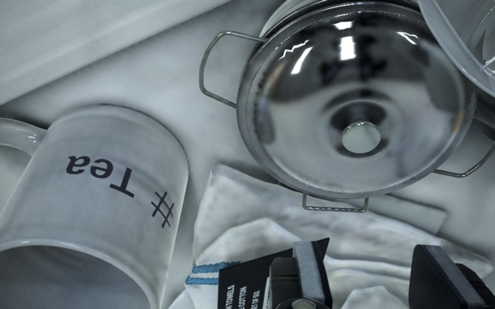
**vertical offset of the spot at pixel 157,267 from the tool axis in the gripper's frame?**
Down 3.1 cm.

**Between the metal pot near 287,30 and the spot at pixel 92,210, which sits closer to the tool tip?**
The metal pot near 287,30.

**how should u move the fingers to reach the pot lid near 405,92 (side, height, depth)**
Right 2.5 cm / up 4.6 cm / forward 6.2 cm.

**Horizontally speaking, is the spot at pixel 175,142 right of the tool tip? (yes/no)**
No.

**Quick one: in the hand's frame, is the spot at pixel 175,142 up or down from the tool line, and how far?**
Up 0.9 cm.

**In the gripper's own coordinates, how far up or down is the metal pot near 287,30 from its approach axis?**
Up 6.9 cm.

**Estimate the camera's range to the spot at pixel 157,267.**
About 24.0 cm.

